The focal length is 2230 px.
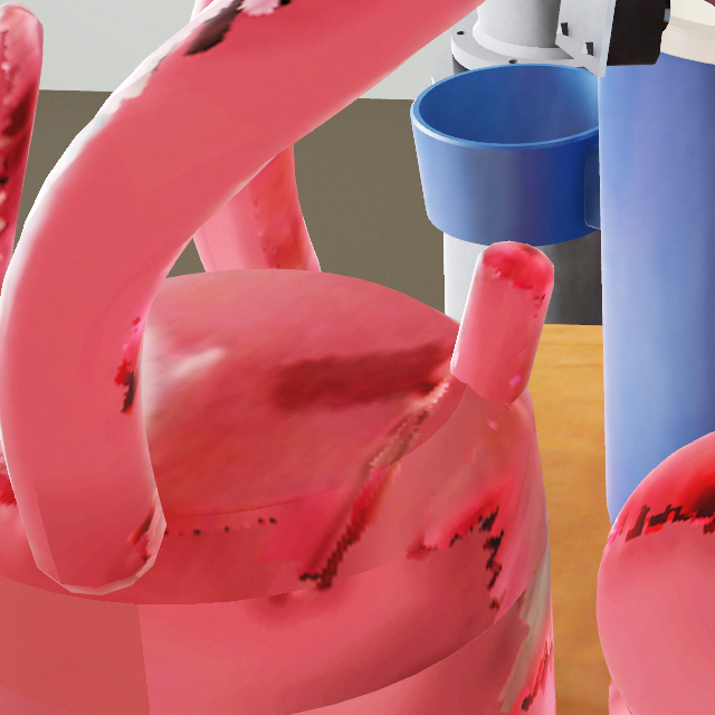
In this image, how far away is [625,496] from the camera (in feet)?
2.416

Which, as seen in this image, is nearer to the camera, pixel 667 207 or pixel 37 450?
pixel 37 450

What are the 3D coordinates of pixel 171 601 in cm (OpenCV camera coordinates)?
(-3.2, 4.2, 38.0)

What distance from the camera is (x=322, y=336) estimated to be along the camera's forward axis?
1.435 ft

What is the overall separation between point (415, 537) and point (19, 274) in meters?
0.094

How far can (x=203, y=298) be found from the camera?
0.457 m

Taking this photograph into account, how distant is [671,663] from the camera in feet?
1.377

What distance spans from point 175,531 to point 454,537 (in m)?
0.049

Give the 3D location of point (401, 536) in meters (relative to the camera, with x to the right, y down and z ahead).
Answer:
(0.008, 0.031, 0.389)

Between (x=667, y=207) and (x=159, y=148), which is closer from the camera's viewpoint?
(x=159, y=148)

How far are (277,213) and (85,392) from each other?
14.3 cm

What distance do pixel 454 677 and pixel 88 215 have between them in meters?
0.124

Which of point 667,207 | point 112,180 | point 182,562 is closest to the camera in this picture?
point 112,180

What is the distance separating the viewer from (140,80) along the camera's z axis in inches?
13.08

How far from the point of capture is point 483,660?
0.409 meters

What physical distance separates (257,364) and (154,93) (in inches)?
4.19

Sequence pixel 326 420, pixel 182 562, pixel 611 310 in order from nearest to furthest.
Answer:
1. pixel 182 562
2. pixel 326 420
3. pixel 611 310

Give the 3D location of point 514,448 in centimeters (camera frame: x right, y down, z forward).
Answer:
(2.9, 1.7, 41.3)

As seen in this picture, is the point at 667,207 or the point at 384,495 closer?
the point at 384,495

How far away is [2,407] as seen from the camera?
13.56 inches

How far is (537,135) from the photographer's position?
2.664 ft

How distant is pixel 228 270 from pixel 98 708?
4.42 inches

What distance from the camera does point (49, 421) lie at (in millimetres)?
341
